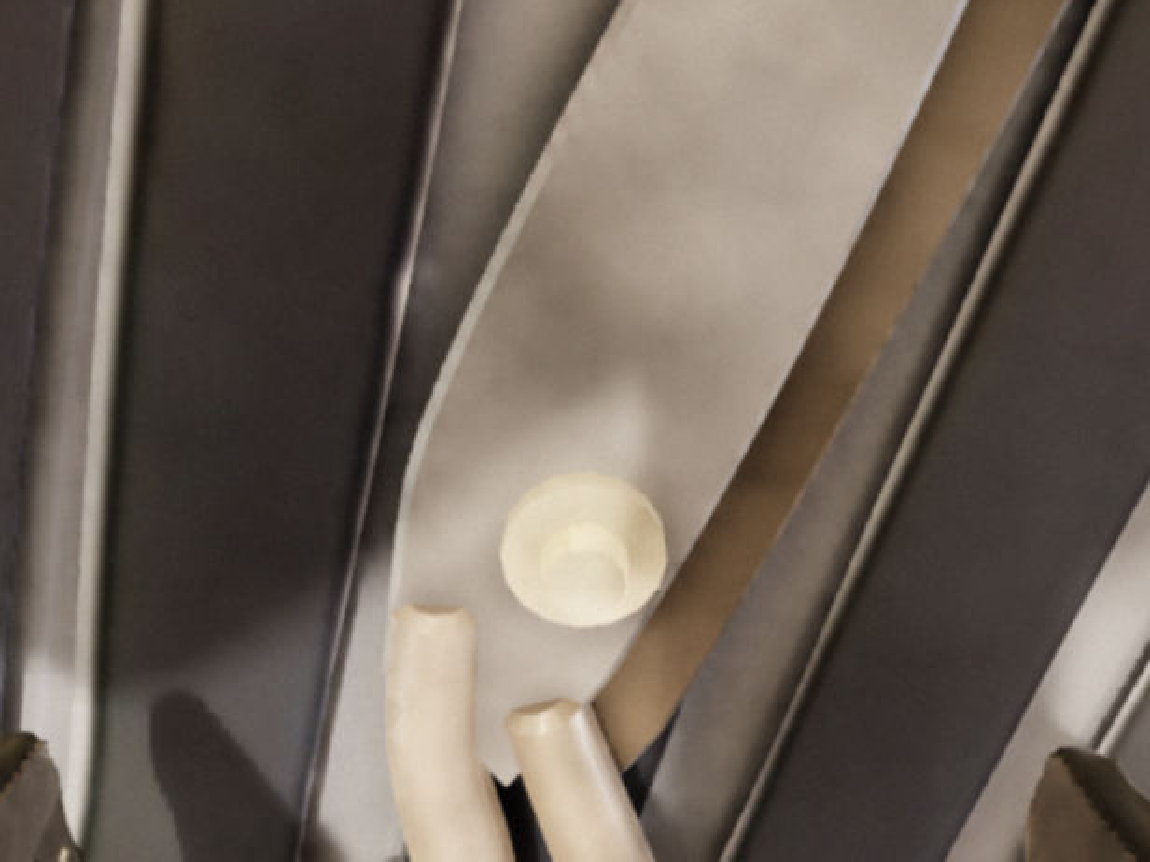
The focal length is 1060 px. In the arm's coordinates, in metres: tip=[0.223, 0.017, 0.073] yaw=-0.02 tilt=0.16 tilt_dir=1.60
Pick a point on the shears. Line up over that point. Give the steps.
Shears: at (751, 342)
Going straight down, the gripper lands at: (548, 737)
Offset right in the picture ≈ 0.016 m
Offset up in the picture ≈ 0.039 m
Picture right, in the arm's axes = (cos(yaw), sin(yaw)) = (cos(-0.02), sin(-0.02)) = (1.000, -0.020)
Picture up, in the arm's axes = (-sin(yaw), cos(yaw)) = (0.020, 1.000)
Move = offset right × picture right + offset up × picture up = 0.016 × (1.000, -0.020) + 0.039 × (0.020, 1.000) = (0.017, 0.039) m
Target = tip + move = (0.223, 0.017) + (0.017, 0.039) = (0.240, 0.056) m
Length of the move = √(0.017² + 0.039²) = 0.043 m
Lined up to begin with (within 0.02 m)? 0.043 ≥ 0.02, so no
